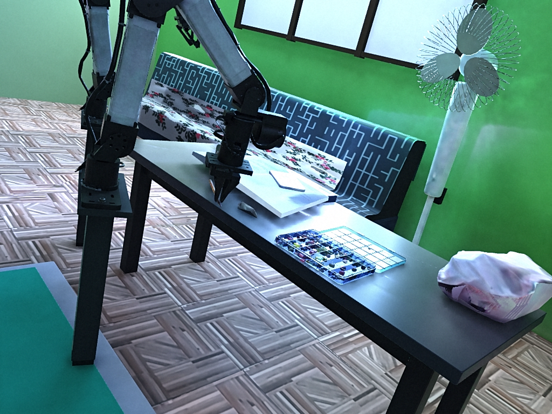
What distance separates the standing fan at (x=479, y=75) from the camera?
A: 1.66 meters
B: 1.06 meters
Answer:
A
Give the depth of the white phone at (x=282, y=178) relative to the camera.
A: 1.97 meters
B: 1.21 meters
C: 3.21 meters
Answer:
B
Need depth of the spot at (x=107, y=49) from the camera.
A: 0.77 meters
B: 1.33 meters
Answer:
B
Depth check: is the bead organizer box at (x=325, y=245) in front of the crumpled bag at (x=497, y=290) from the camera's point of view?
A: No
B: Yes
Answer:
A
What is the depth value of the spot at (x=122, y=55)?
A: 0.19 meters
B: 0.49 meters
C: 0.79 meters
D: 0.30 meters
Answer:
C
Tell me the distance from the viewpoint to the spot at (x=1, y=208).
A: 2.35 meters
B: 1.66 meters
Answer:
B
